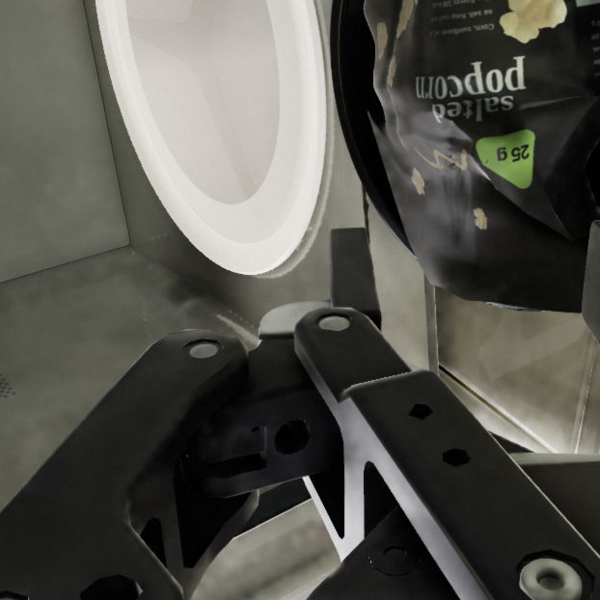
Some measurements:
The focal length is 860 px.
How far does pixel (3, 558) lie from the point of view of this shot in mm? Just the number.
84

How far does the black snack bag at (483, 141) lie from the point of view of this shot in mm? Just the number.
268

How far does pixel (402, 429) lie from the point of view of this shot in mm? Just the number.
93

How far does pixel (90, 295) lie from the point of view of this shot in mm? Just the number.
649

